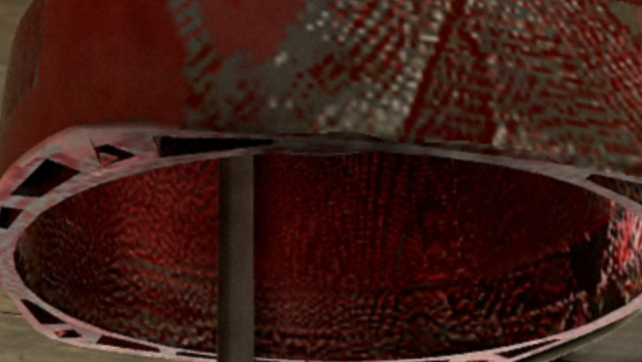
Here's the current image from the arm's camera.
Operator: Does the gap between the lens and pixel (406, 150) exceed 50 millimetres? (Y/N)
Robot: Y.
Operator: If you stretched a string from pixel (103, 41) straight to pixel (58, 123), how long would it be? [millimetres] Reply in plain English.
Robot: The actual distance between pixel (103, 41) and pixel (58, 123) is close to 7 millimetres.
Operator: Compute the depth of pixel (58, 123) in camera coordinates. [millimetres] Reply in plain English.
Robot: The distance from the camera to pixel (58, 123) is 72 millimetres.
